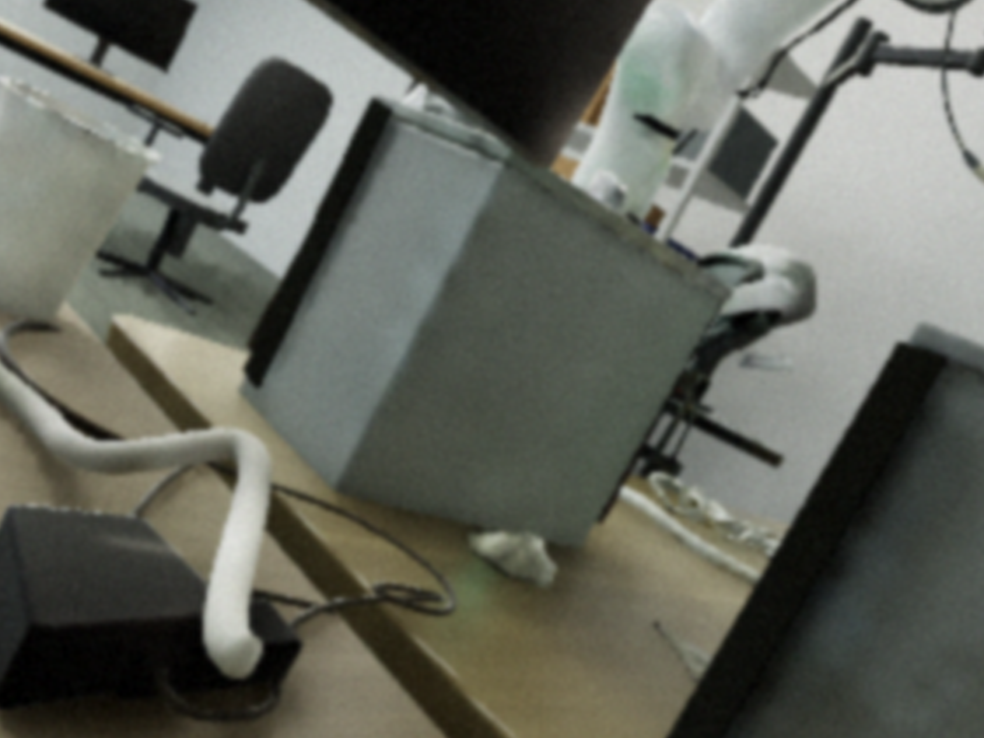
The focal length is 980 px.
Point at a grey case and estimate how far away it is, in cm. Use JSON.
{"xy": [474, 306], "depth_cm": 52.3}
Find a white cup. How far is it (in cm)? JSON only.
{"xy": [54, 197], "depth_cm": 51.9}
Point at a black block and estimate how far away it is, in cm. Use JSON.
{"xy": [138, 620], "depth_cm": 26.0}
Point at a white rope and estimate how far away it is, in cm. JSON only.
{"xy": [222, 634], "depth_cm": 26.2}
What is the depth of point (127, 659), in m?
0.263
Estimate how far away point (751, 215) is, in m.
1.725
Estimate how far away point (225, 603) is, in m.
0.274
